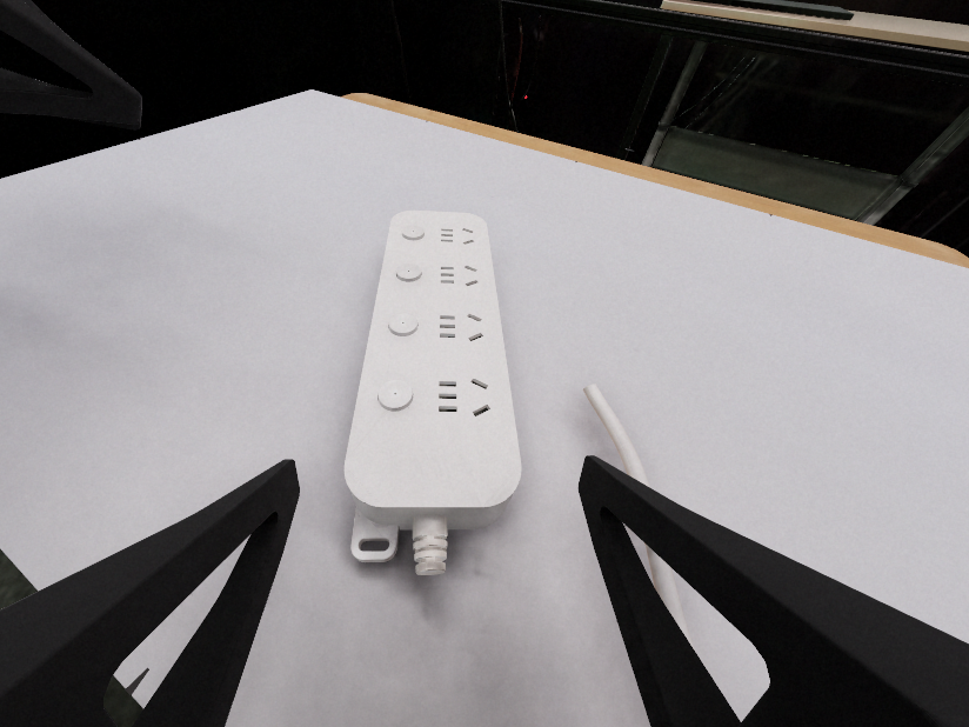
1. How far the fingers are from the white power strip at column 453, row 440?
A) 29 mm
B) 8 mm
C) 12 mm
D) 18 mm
A)
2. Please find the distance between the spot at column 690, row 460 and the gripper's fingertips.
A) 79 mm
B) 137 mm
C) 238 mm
B)
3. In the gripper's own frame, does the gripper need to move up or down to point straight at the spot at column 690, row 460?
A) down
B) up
A)
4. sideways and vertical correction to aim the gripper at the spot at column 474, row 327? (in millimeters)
right: 18 mm and up: 17 mm
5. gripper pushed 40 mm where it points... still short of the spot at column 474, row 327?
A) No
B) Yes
B)
